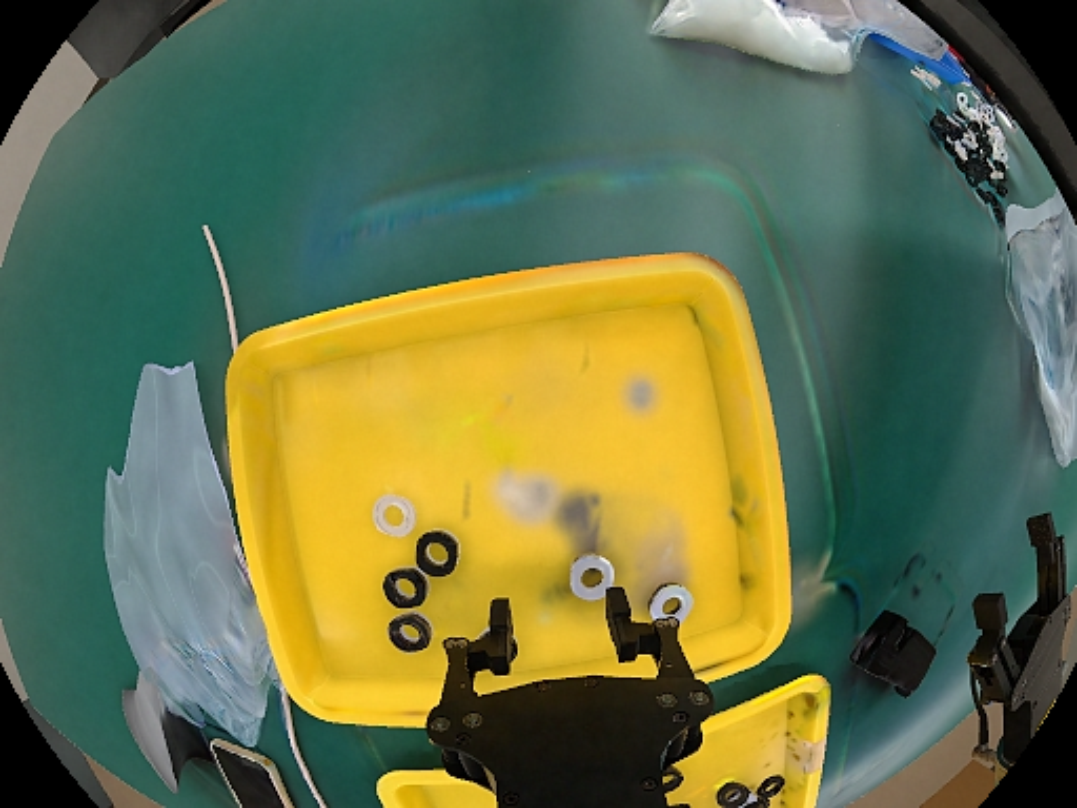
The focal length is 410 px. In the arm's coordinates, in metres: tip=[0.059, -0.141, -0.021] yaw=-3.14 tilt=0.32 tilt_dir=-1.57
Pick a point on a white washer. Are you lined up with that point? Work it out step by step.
White washer: at (385, 529)
Going straight down, the gripper lands at: (553, 572)
Offset right in the picture ≈ -0.098 m
Offset up in the picture ≈ 0.033 m
Picture right, in the arm's axes = (cos(yaw), sin(yaw)) = (cos(-3.14), sin(-3.14)) = (-1.000, -0.002)
Picture up, in the arm's axes = (-sin(yaw), cos(yaw)) = (0.002, -1.000)
Move = offset right * picture right + offset up * picture up = -0.098 * (-1.000, -0.002) + 0.033 * (0.002, -1.000) = (0.098, -0.033) m
Target = tip + move = (0.059, -0.141) + (0.098, -0.033) = (0.157, -0.174) m
Distance to move = sqrt(0.098^2 + (-0.033)^2) = 0.103 m
Lined up (within 0.02 m)? 0.103 >= 0.02, so no
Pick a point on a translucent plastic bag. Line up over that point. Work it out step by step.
Translucent plastic bag: at (219, 638)
Going straight down, the gripper lands at: (553, 572)
Offset right in the picture ≈ -0.230 m
Offset up in the picture ≈ -0.045 m
Picture right, in the arm's axes = (cos(yaw), sin(yaw)) = (cos(-3.14), sin(-3.14)) = (-1.000, -0.002)
Picture up, in the arm's axes = (-sin(yaw), cos(yaw)) = (0.002, -1.000)
Move = offset right * picture right + offset up * picture up = -0.230 * (-1.000, -0.002) + (-0.045) * (0.002, -1.000) = (0.230, 0.045) m
Target = tip + move = (0.059, -0.141) + (0.230, 0.045) = (0.289, -0.096) m
Distance to move = sqrt(0.230^2 + 0.045^2) = 0.234 m
Lined up already (within 0.02 m)? 0.234 >= 0.02, so no
